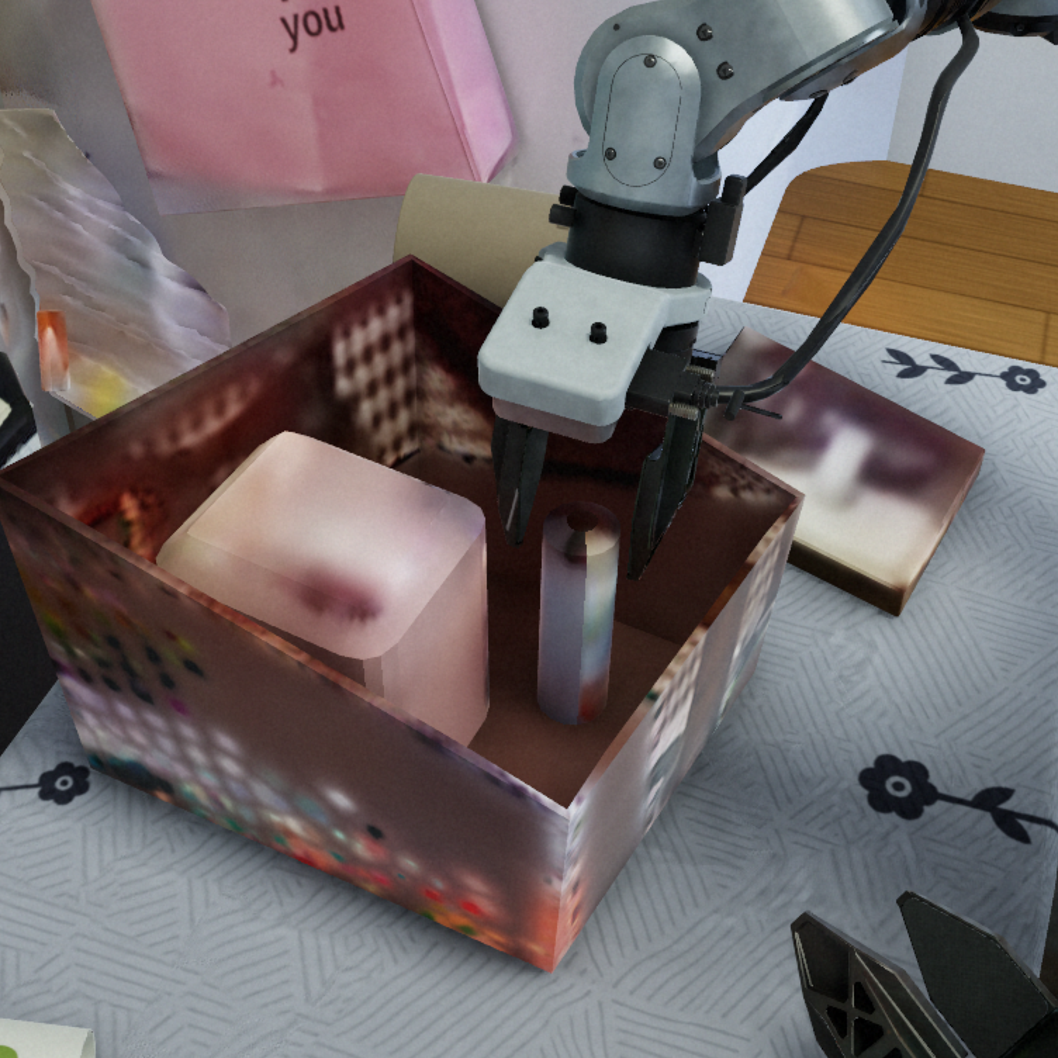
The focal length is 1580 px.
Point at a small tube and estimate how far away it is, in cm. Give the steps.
Pixel: (590, 578)
Endpoints: (540, 610), (613, 615)
Apparent span = √((613 − 540)² + (615 − 610)²) = 73 px
Actual span ≈ 2.9 cm
Distance = focal length × actual span / apparent span = 1580 × 2.9 / 73 = 62.8 cm
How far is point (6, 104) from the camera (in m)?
1.565
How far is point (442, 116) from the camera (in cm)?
131.3
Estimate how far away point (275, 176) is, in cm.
140.1
